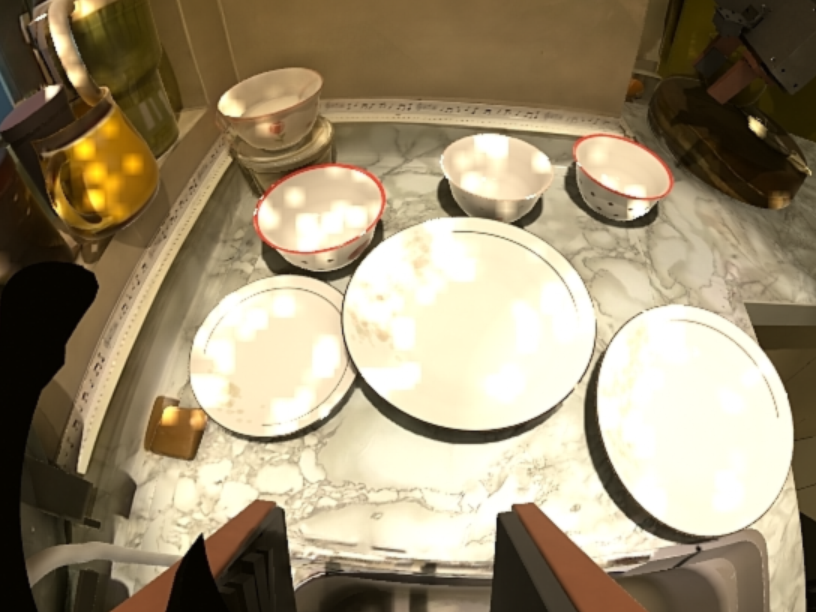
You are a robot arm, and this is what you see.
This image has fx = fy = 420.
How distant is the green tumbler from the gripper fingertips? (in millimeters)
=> about 367 mm
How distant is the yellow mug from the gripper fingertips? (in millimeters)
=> about 303 mm
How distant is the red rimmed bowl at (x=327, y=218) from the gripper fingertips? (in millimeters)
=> about 381 mm
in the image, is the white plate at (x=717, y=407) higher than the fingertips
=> yes
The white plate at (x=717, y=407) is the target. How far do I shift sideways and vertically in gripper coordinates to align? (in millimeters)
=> right: 264 mm; down: 23 mm
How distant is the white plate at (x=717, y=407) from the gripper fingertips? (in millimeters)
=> about 344 mm
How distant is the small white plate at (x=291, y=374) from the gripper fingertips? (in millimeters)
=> about 273 mm
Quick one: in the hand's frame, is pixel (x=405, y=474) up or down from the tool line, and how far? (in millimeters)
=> down: 54 mm
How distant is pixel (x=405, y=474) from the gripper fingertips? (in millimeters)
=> about 224 mm
